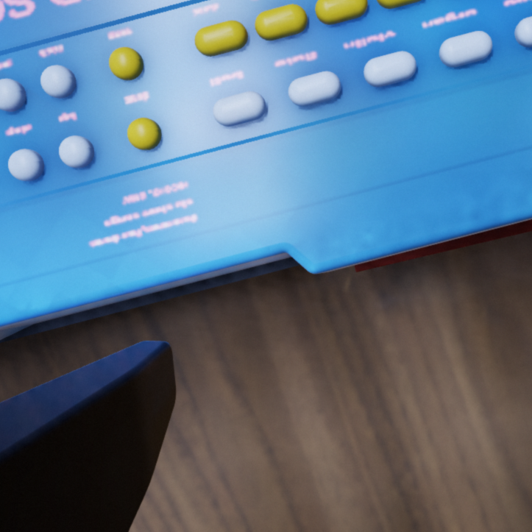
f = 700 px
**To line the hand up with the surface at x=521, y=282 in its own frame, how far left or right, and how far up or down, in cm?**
Right: 3 centimeters, down: 3 centimeters.

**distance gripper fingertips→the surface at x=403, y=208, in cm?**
5 centimeters.

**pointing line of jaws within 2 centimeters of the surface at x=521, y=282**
Nope.

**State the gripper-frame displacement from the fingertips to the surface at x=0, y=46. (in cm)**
Left: 9 centimeters, up: 5 centimeters, forward: 5 centimeters.

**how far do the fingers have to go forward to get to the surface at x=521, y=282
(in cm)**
12 centimeters.

